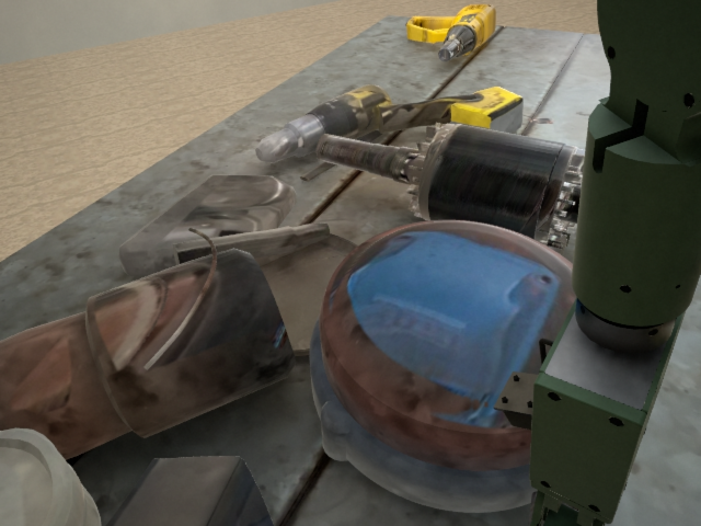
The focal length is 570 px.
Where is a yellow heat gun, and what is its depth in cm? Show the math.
Location: (471, 33)
Endpoints: (418, 41), (496, 25)
Apparent size = sqrt((496 - 418)**2 + (41 - 25)**2) = 80 px
True size ~ 17.9 cm
Depth = focal length * true size / apparent size = 570 * 17.9 / 80 = 127.5 cm
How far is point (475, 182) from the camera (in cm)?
62.6
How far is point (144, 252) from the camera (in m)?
0.652
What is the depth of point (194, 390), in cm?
43.8
